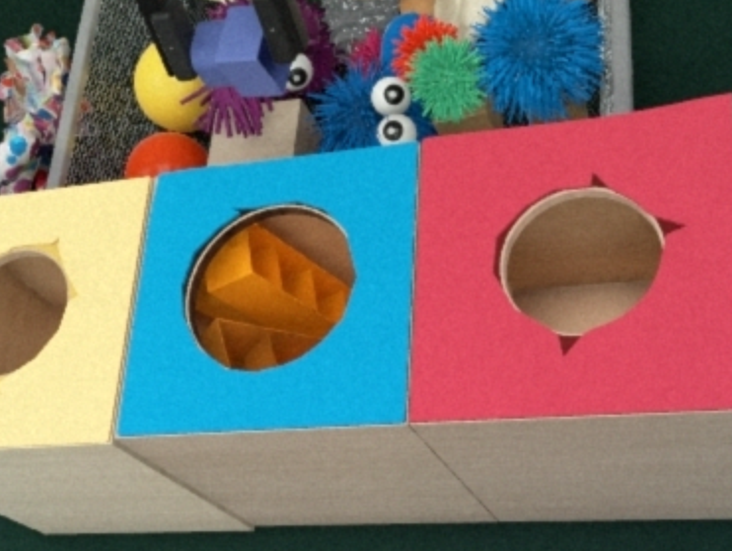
Is the wooden box at 588,279 out past 30 cm from the camera?
(1) No
(2) Yes
2
I want to know how far pixel 650,480 is from pixel 419,30.
(1) 236.6 cm
(2) 26.9 cm
(3) 55.5 cm
(4) 114.6 cm
2
What is the distance between the camera and pixel 419,30?
(1) 63.7 cm
(2) 30.7 cm
(3) 14.8 cm
1
Please report the distance between the lens and the blue spiky ball at 555,54.
(1) 60.1 cm
(2) 104.1 cm
1
What is the depth value of pixel 289,380?
(1) 48.2 cm
(2) 96.7 cm
1
Which is closer to where the photo was taken from, pixel 650,480 or pixel 650,22?
(1) pixel 650,22
(2) pixel 650,480
2
Tell me how far into the scene pixel 592,309 sits, measured from the camera.
(1) 32.0 cm
(2) 16.9 cm
(3) 60.9 cm
3
distance from camera to pixel 407,198?
(1) 50.0 cm
(2) 82.3 cm
1
